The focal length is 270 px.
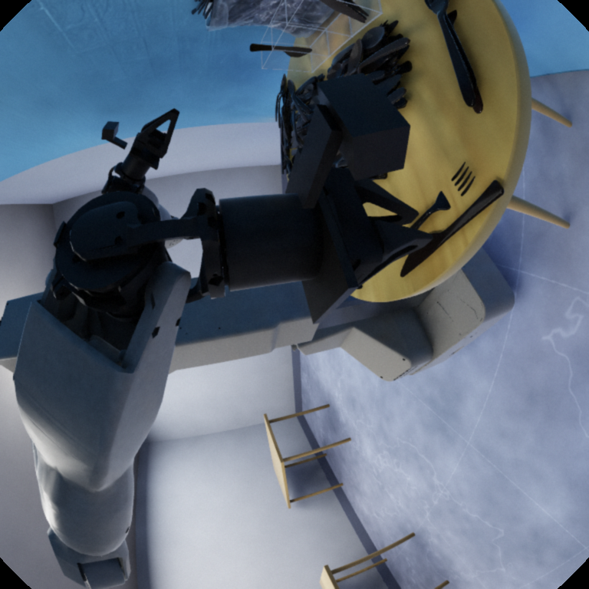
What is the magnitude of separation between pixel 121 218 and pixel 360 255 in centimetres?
12.4

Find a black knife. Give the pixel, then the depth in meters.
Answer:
(488, 199), 0.166 meters

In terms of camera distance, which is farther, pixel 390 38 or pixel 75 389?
pixel 390 38

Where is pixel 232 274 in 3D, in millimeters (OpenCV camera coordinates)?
(-33, -11, 142)

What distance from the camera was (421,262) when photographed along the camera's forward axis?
0.263m

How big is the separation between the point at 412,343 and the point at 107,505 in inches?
34.66

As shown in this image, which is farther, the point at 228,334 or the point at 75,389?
the point at 228,334

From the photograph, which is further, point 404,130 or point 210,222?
point 210,222

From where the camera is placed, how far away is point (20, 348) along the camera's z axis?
10.7cm

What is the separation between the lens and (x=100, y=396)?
0.110 meters

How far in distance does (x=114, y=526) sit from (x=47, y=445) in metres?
0.112

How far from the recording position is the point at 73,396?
0.355ft

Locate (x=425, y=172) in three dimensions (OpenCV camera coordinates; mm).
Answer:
(130, -122, 231)

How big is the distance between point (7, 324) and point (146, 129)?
24.02 inches

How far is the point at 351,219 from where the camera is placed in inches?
5.88

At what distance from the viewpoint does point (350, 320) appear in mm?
796

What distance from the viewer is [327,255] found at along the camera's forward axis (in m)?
0.148

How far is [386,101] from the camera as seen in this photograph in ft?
0.266
